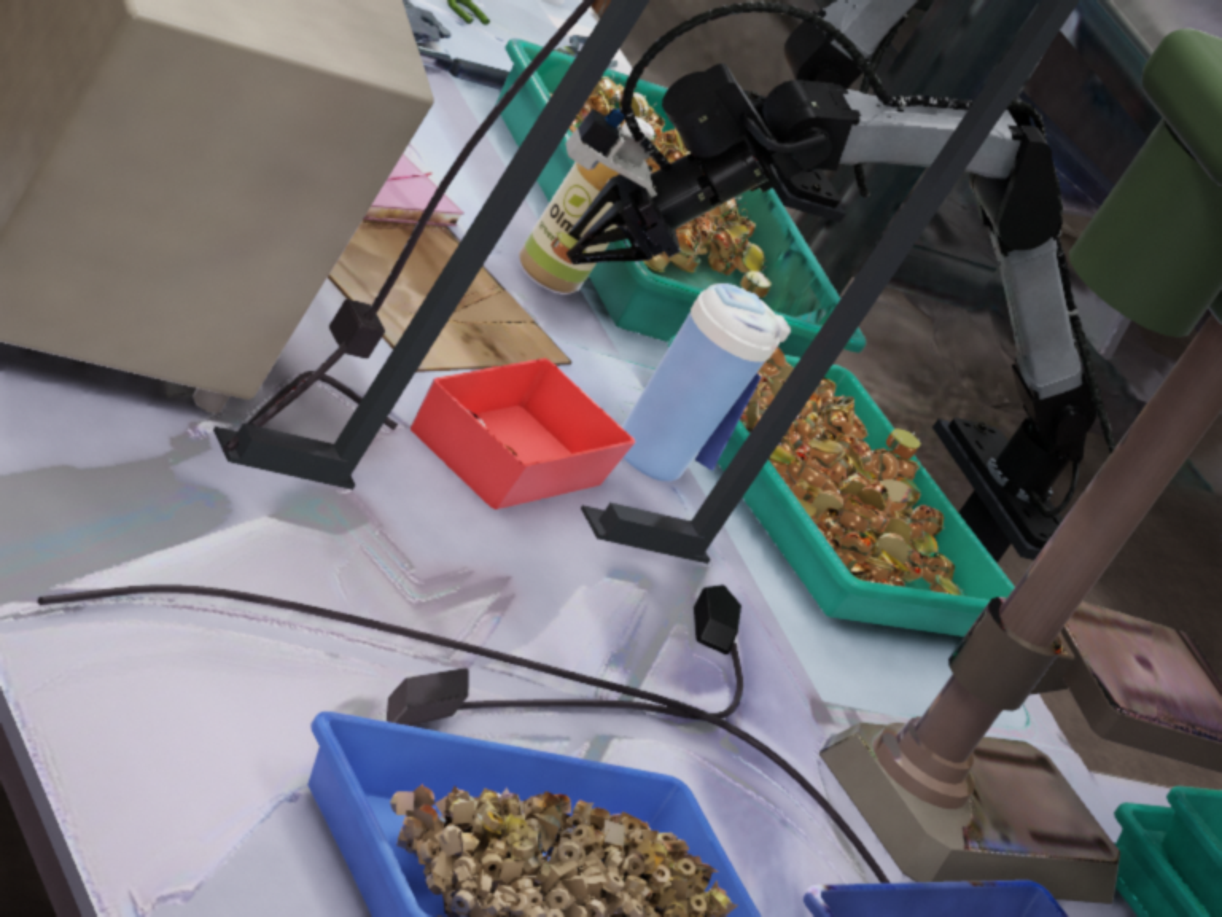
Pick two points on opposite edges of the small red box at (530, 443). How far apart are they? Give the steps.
True span ≈ 16.2 cm
Opposite edges: (456, 374), (580, 490)
Apparent span = sqrt((580 - 456)^2 + (490 - 374)^2) = 170 px
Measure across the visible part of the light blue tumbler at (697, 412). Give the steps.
True span ≈ 9.2 cm
Opposite edges: (647, 382), (731, 433)
Apparent span = sqrt((731 - 647)^2 + (433 - 382)^2) = 98 px
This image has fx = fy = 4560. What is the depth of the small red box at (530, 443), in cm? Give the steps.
Depth = focal length * true span / apparent span = 4560 * 16.2 / 170 = 434.5 cm
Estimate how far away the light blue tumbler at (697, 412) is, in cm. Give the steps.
Depth = focal length * true span / apparent span = 4560 * 9.2 / 98 = 428.1 cm
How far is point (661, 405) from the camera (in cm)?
423.5
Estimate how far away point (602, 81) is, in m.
4.754
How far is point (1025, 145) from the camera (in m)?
4.356
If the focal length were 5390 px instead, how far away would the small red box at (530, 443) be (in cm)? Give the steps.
Depth = focal length * true span / apparent span = 5390 * 16.2 / 170 = 513.6 cm
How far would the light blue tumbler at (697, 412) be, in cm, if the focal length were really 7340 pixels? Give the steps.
Depth = focal length * true span / apparent span = 7340 * 9.2 / 98 = 689.1 cm
